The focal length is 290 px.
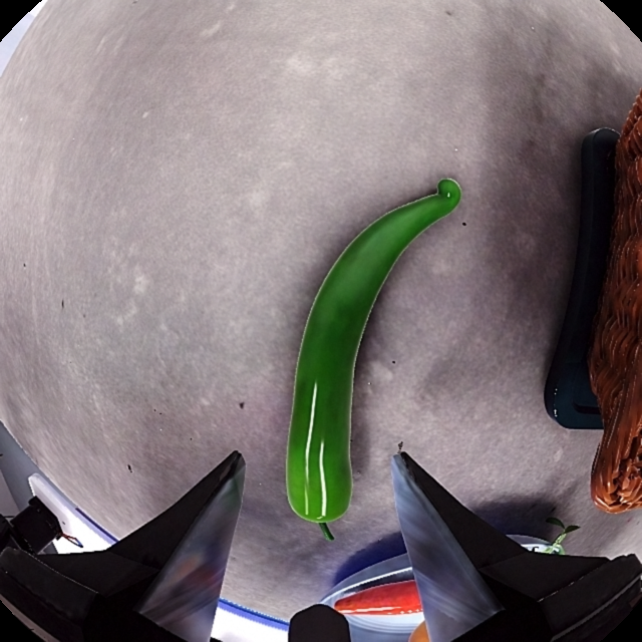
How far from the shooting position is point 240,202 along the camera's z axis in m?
0.117

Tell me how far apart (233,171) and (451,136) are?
0.317 ft

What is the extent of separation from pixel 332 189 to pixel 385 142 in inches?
1.21

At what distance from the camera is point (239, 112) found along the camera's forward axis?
4.27 inches

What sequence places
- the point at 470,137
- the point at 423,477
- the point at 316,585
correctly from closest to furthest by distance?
the point at 423,477 → the point at 470,137 → the point at 316,585

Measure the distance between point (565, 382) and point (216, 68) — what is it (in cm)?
23.1

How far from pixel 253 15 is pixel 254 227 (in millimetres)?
130

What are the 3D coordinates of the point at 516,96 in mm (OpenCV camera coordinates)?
(93, -107, 88)

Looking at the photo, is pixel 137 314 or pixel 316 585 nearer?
pixel 137 314

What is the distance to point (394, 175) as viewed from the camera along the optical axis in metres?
0.106

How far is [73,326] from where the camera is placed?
0.145 meters

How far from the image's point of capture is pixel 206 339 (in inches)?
5.15

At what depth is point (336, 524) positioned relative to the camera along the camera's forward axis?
0.143m

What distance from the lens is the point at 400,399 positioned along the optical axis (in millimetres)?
124

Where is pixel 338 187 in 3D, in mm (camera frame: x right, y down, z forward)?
(7, -54, 110)

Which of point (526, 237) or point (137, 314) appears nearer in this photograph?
point (526, 237)

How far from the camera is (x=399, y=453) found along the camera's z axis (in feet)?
0.301

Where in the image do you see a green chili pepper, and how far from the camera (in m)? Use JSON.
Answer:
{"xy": [333, 366], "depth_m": 0.096}
